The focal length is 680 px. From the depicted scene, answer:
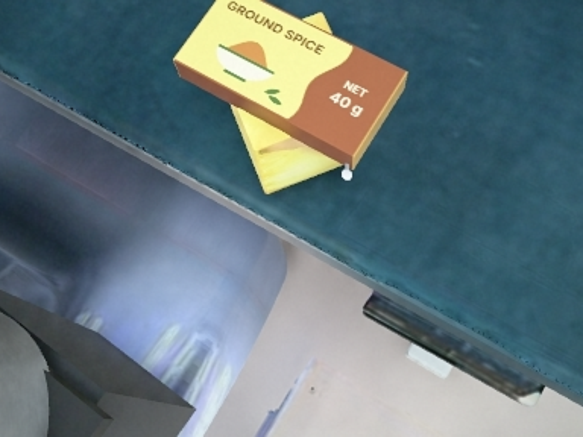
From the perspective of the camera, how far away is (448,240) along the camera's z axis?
444 mm

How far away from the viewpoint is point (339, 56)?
0.385 metres

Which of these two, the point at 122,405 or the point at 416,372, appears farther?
the point at 416,372

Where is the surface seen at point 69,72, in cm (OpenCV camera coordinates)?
(-16.4, -10.8, 49.8)

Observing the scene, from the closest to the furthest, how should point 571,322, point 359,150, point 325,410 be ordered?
point 359,150
point 571,322
point 325,410

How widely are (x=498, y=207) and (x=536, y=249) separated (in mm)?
36

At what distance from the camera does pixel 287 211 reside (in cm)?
45.6

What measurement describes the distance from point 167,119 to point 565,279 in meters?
0.286

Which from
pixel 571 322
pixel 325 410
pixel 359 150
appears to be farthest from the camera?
pixel 325 410

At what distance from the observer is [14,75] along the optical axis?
50.7cm

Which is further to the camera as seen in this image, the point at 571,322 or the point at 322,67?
the point at 571,322

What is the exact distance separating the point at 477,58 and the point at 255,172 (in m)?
0.175

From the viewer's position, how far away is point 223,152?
0.472 meters

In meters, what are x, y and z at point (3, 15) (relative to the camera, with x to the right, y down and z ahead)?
(-0.221, -0.155, 0.516)

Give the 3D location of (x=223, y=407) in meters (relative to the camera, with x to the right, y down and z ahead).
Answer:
(-0.106, 0.298, 1.070)

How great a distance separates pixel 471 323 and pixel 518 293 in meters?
0.035

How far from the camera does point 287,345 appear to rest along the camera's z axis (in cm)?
109.4

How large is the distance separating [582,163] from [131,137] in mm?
307

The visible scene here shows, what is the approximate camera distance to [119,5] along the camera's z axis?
51.3 cm

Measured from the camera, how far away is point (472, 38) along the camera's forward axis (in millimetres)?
487

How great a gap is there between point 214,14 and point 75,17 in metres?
0.168

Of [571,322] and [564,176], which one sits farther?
[564,176]

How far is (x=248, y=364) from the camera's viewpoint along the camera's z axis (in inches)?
42.84
